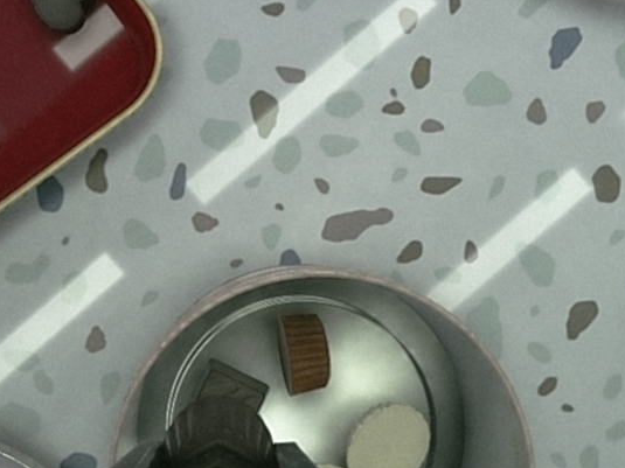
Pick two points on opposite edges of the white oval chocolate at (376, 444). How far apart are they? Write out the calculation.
True size ≈ 2.9 cm
Opposite edges: (349, 435), (423, 460)
Size in the image = √((423 − 349)² + (460 − 435)²) = 78 px
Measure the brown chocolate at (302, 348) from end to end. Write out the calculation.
True size ≈ 3.0 cm
Opposite edges: (298, 314), (309, 391)
Size in the image = √((309 − 298)² + (391 − 314)²) = 78 px
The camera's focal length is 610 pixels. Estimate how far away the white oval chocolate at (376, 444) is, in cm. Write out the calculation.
Depth = focal length × true size / size in the image = 610 × 2.9 / 78 = 22.7 cm
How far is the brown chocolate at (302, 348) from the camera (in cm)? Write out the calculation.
Depth = focal length × true size / size in the image = 610 × 3.0 / 78 = 23.5 cm
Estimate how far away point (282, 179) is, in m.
0.26
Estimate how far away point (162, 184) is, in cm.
25.6
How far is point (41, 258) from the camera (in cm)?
25.5
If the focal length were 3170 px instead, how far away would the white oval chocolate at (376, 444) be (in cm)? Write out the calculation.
Depth = focal length × true size / size in the image = 3170 × 2.9 / 78 = 117.9 cm
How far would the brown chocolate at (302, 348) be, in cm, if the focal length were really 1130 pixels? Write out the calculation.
Depth = focal length × true size / size in the image = 1130 × 3.0 / 78 = 43.5 cm
